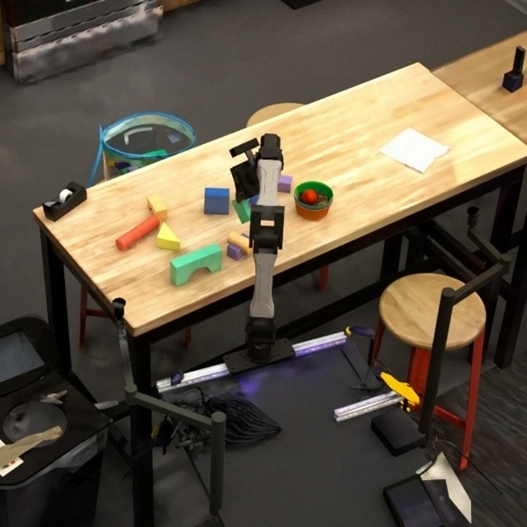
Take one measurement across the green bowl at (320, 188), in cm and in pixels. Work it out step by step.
True size ≈ 11.9 cm
Edges: (294, 194), (333, 194)
Size in pixels = 333 - 294 = 39 px
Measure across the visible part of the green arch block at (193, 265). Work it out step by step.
True size ≈ 16.1 cm
Edges: (170, 275), (222, 254)
Size in pixels = √((222 - 170)² + (275 - 254)²) = 56 px
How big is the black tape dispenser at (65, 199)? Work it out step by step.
True size ≈ 14.5 cm
Edges: (45, 214), (83, 187)
Size in pixels = √((83 - 45)² + (214 - 187)²) = 47 px
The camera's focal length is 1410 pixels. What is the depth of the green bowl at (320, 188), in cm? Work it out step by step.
Distance = focal length × true size / size in pixels = 1410 × 11.9 / 39 = 430.2 cm
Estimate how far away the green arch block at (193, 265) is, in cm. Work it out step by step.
Distance = focal length × true size / size in pixels = 1410 × 16.1 / 56 = 405.4 cm
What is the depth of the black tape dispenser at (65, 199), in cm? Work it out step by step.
Distance = focal length × true size / size in pixels = 1410 × 14.5 / 47 = 435.0 cm
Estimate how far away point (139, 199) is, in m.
4.315
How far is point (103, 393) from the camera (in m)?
5.054
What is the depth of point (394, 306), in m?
4.451
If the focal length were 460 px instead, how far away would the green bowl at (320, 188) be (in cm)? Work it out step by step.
Distance = focal length × true size / size in pixels = 460 × 11.9 / 39 = 140.4 cm
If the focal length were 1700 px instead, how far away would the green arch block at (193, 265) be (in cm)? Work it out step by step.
Distance = focal length × true size / size in pixels = 1700 × 16.1 / 56 = 488.8 cm
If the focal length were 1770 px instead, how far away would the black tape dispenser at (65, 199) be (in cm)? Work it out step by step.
Distance = focal length × true size / size in pixels = 1770 × 14.5 / 47 = 546.1 cm
